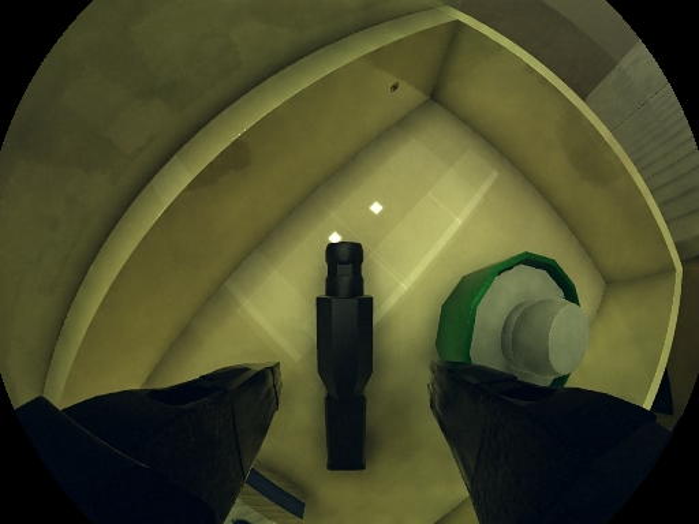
In the real scene, the green round container near (475, 288) and pixel (575, 307) are separated by 4 cm, point to point.
In the real scene, the black mouthpiece near (341, 426) and pixel (408, 373) are separated by 4 cm, point to point.
In the real scene, pixel (475, 79) and pixel (415, 180) are separated by 7 cm, point to point.
In the real scene, pixel (333, 386) and pixel (317, 430) are separated by 3 cm, point to point.
Looking through the camera, the black mouthpiece near (341, 426) is about 8 cm away.
From where the picture was taken, the green round container near (475, 288) is about 8 cm away.
The distance from the camera to pixel (333, 386) is 8 cm.
